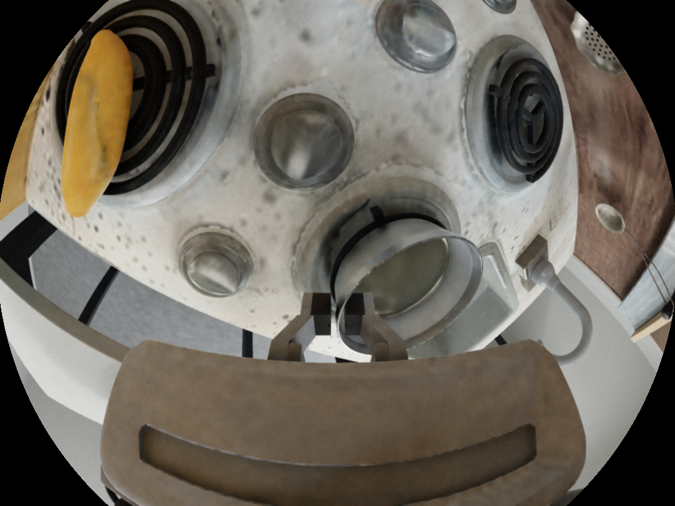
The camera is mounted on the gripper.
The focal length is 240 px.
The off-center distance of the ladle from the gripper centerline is 31.9 cm to the right.
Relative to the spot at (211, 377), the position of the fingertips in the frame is higher.
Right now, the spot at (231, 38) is 14.3 cm from the gripper tips.
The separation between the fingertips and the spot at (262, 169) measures 8.0 cm.
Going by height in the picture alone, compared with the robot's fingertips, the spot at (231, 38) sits higher.
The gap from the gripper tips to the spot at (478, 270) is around 8.7 cm.
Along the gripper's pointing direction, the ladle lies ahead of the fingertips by 6.0 cm.
